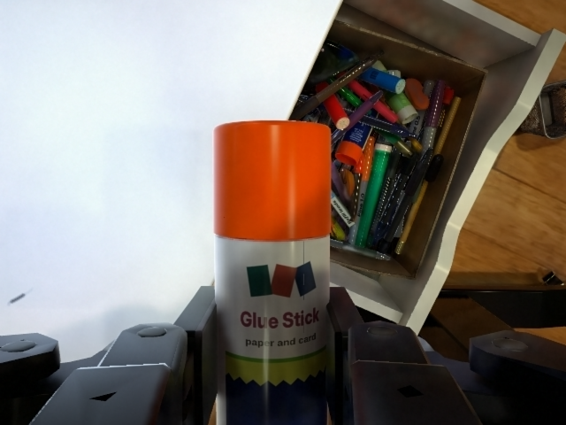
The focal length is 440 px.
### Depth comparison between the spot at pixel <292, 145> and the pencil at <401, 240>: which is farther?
The more distant is the pencil at <401, 240>.

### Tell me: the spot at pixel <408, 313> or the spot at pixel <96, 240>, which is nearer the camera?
The closer one is the spot at pixel <96, 240>.

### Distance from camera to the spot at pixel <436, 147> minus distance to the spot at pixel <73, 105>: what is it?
Just about 13.0 inches.

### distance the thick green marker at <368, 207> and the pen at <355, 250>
Looks like 2.2 inches.

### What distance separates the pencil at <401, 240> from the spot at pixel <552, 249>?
Best guess: 24.1 inches.

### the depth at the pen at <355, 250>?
I'd estimate 19.1 inches.

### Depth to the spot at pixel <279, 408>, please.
The camera is 3.7 inches from the spot at pixel <279, 408>.

